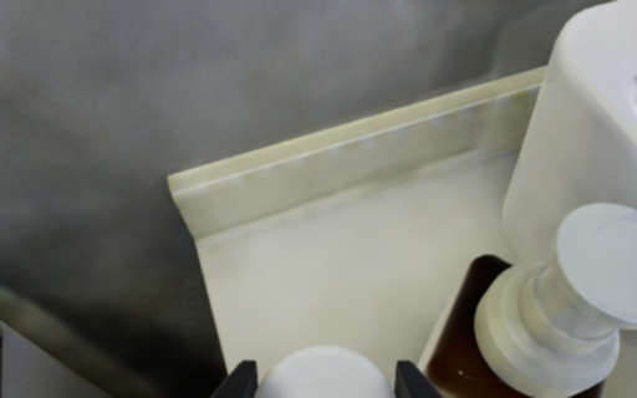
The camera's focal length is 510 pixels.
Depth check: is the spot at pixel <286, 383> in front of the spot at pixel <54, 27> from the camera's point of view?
yes
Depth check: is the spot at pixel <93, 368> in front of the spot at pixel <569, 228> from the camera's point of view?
no
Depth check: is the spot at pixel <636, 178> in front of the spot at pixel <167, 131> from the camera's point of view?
yes
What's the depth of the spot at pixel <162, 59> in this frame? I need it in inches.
8.1 in
